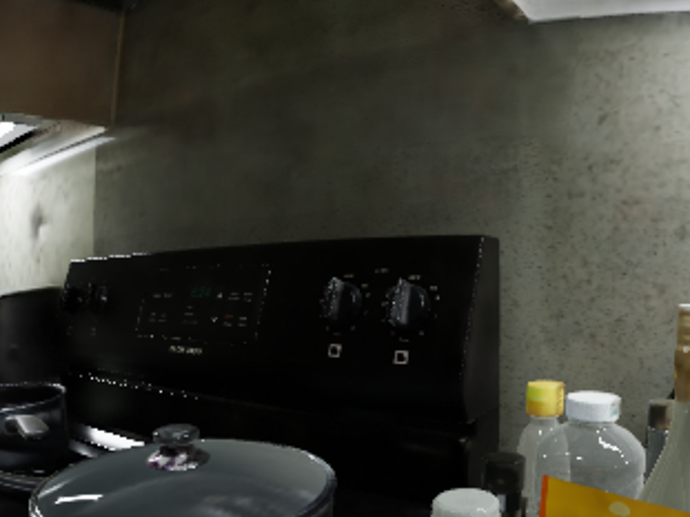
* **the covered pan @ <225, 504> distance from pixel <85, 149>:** 91 centimetres
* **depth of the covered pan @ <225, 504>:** 40 centimetres
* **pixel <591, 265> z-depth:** 57 centimetres
